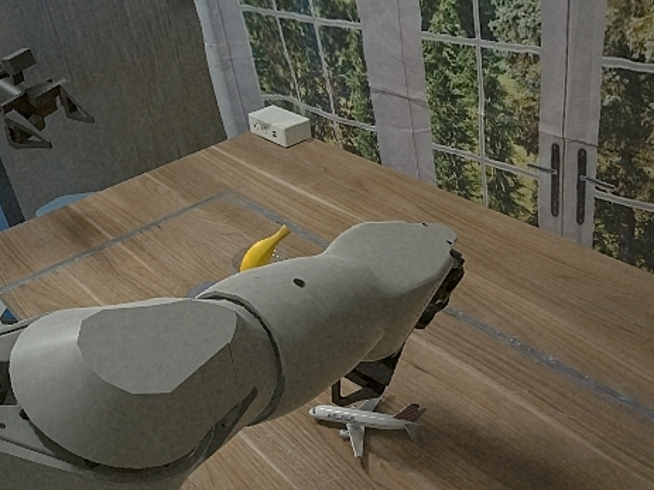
Input: Distance from the spot at pixel (199, 356) to the white box located at (277, 122)?
Output: 131 cm
Input: Distance from the toy airplane located at (404, 420) to the banana located at (260, 259)?
Output: 28 cm
Input: Distance from the spot at pixel (62, 468) to the spot at pixel (98, 199)?
Output: 127 cm
Input: Distance from the spot at pixel (45, 102) to the spot at pixel (206, 21)?
Output: 55 cm
Input: Distance from the spot at pixel (495, 164) to the spot at pixel (527, 182)?
Output: 7 cm
Input: Is the camera more than 300 cm away from the white box located at (277, 122)? Return a boolean.
Output: false
Input: What depth does the camera see the spot at pixel (98, 199) at?
Output: 154 cm
Input: Distance from camera: which is greater, the toy airplane located at (404, 420) or the spot at pixel (206, 21)?
Output: the spot at pixel (206, 21)
